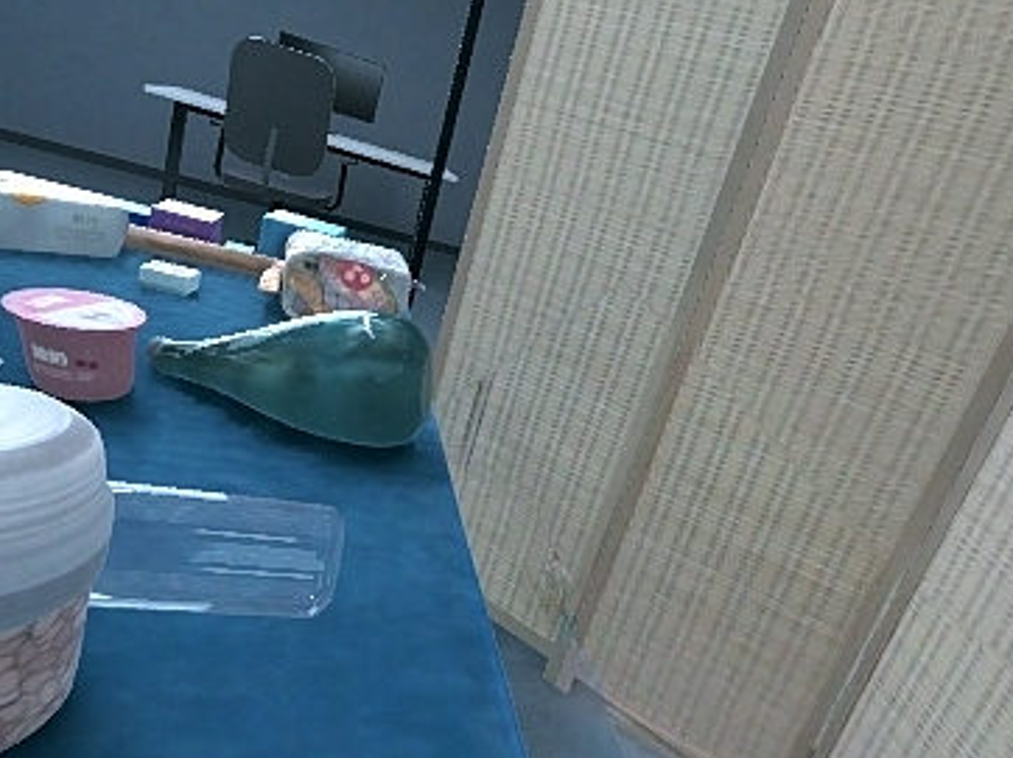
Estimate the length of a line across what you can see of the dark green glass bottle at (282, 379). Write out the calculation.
Physical size ≈ 18.1 cm
Opposite edges: (184, 379), (433, 379)
Size in pixels = 433 − 184 = 249 px
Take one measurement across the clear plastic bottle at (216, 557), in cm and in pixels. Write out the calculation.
Physical size ≈ 5.0 cm
Opposite edges: (211, 612), (224, 492)
Size in pixels = √((224 − 211)² + (612 − 492)²) = 121 px
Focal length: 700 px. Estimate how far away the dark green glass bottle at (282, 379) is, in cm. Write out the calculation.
Distance from the camera = focal length × physical size ÷ size in pixels = 700 × 18.1 ÷ 249 = 50.9 cm
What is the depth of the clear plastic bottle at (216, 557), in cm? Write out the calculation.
Distance from the camera = focal length × physical size ÷ size in pixels = 700 × 5.0 ÷ 121 = 28.9 cm
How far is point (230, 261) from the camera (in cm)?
81.2
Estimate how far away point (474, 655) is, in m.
0.342
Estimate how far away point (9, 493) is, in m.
0.196
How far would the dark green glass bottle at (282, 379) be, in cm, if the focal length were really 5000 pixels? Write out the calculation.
Distance from the camera = focal length × physical size ÷ size in pixels = 5000 × 18.1 ÷ 249 = 363.5 cm
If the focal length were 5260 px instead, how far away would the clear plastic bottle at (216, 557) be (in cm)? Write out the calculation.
Distance from the camera = focal length × physical size ÷ size in pixels = 5260 × 5.0 ÷ 121 = 217.4 cm
